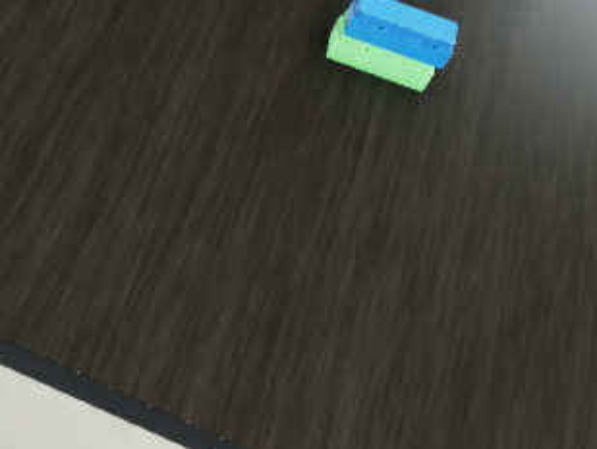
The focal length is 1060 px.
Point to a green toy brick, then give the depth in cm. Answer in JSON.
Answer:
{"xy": [360, 51], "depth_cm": 57.1}

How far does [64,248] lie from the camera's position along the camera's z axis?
1.510 ft

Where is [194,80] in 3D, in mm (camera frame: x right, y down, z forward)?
(-53, -73, 538)

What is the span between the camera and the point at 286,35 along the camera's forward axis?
57.7cm

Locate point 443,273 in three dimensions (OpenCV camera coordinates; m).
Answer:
(0.070, 0.024, 0.524)

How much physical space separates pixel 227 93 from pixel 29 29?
104 mm

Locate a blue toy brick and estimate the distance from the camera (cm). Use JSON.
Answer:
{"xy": [433, 31], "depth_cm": 55.8}

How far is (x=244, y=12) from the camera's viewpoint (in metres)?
0.576

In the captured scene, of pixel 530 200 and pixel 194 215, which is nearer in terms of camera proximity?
pixel 194 215

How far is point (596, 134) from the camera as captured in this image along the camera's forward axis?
0.615 meters

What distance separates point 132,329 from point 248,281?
6.2 cm

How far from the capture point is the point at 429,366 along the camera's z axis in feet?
1.616

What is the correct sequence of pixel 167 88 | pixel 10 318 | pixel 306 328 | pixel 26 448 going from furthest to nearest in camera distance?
pixel 26 448 → pixel 167 88 → pixel 306 328 → pixel 10 318

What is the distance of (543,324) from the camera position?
52.8 cm

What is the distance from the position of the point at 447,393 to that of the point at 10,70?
0.256 meters

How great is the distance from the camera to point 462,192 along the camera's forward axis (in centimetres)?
55.7

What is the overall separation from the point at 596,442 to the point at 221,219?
0.200 metres

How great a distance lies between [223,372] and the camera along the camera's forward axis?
455mm

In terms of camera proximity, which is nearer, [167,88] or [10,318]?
[10,318]
